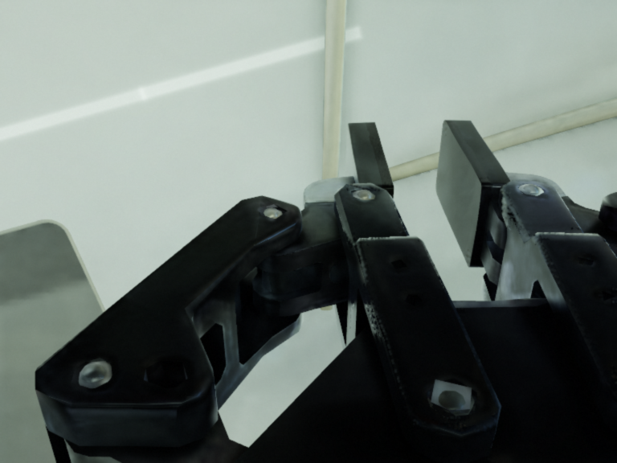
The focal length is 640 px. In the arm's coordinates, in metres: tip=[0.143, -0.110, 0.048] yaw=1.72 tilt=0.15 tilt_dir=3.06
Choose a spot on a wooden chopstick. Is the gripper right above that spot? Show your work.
Wooden chopstick: at (334, 136)
Going straight down, the gripper lands at: (367, 107)
Offset right in the image ≈ -0.012 m
Offset up in the image ≈ -0.009 m
Image right, in the arm's axes = (cos(yaw), sin(yaw)) = (cos(1.72), sin(1.72)) = (-0.149, 0.989)
Image up, in the arm's axes = (-sin(yaw), cos(yaw)) = (-0.989, -0.149)
Move = offset right × image right + offset up × image up = -0.012 × (-0.149, 0.989) + (-0.009) × (-0.989, -0.149) = (0.011, -0.011) m
Goal = tip + move = (0.143, -0.110) + (0.011, -0.011) = (0.154, -0.121) m
Length of the move = √(0.011² + (-0.011)²) = 0.016 m
Lined up (within 0.02 m)? 0.016 < 0.02, so yes
